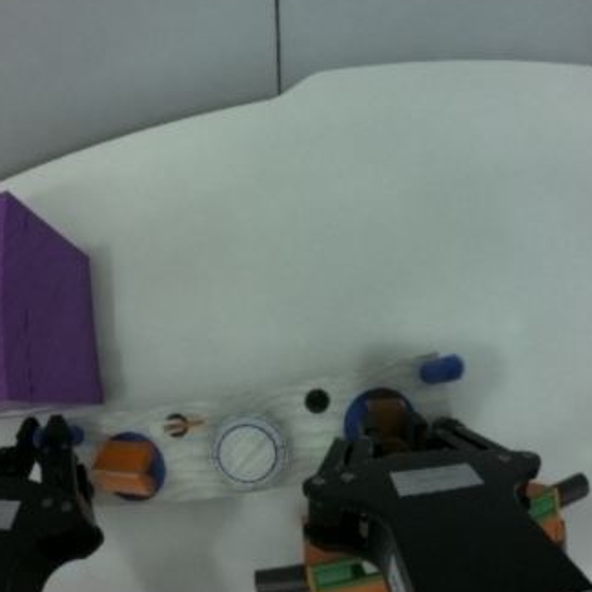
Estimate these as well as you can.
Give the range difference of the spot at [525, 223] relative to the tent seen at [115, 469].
112 mm

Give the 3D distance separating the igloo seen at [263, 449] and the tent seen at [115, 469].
80 mm

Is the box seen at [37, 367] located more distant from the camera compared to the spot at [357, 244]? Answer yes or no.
No

